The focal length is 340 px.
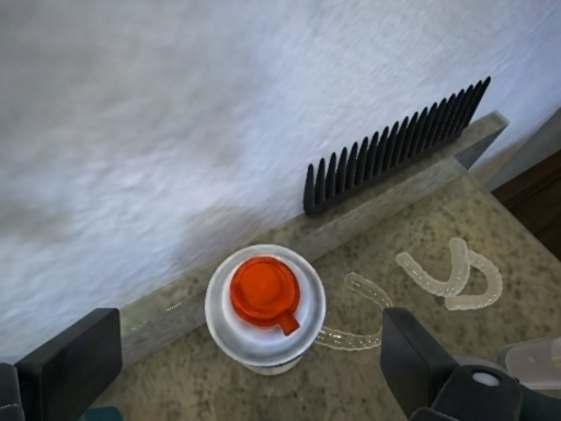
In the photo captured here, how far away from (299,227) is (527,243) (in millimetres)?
239

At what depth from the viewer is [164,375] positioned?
273 mm

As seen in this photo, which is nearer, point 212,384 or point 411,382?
point 411,382

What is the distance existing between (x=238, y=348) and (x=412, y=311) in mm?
188

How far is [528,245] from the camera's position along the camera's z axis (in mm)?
328

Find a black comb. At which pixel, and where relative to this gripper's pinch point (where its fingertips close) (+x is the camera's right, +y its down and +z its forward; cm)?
[402, 148], offset (9.8, -8.6, 12.2)

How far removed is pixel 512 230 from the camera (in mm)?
334

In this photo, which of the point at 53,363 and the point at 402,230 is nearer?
the point at 53,363

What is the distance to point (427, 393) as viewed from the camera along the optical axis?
0.250ft

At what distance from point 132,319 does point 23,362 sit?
152 mm

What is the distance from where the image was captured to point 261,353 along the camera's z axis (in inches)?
6.63

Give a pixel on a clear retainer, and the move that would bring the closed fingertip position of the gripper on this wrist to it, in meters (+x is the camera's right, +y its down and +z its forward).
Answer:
[459, 264], offset (0.171, 0.008, 0.182)

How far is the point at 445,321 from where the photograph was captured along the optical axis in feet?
0.964

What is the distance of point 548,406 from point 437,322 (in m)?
0.250

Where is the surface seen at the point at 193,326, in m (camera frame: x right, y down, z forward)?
(-0.072, 0.095, 0.280)

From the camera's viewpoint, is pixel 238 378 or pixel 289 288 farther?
pixel 238 378

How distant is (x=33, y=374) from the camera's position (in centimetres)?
7.4

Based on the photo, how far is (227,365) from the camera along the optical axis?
276mm

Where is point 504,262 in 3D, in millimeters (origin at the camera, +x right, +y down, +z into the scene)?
(210, 49, 319)

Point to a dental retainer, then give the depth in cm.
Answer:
[496, 275], 30.2 cm
